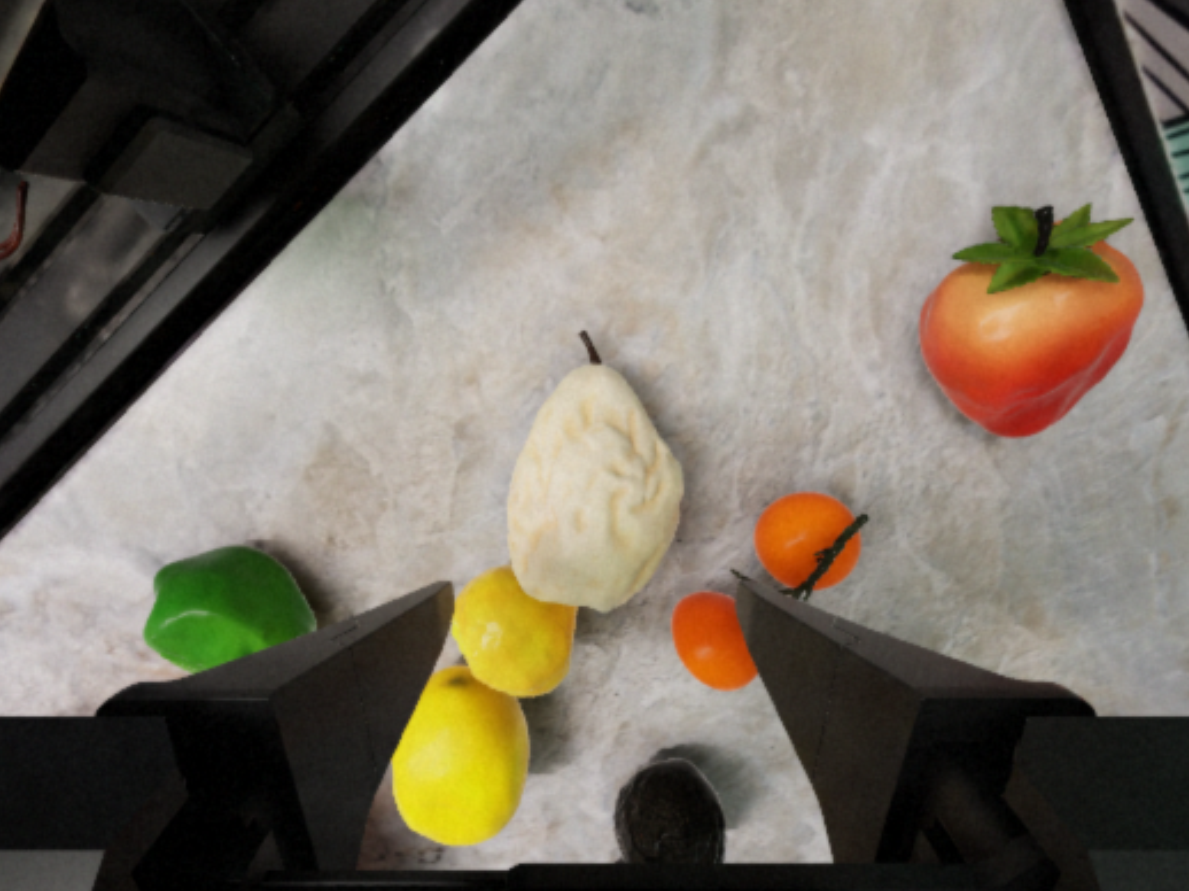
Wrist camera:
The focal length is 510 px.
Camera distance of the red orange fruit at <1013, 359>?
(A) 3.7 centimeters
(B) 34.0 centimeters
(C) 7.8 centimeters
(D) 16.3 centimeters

(D)

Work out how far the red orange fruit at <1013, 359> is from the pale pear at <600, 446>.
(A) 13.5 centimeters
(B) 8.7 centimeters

(A)

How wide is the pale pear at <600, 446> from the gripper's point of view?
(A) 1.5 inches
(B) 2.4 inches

(B)

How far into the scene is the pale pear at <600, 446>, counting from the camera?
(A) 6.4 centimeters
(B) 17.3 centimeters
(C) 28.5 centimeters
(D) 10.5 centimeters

(B)

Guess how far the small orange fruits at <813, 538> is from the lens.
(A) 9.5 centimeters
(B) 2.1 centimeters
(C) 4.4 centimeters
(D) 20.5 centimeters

(D)

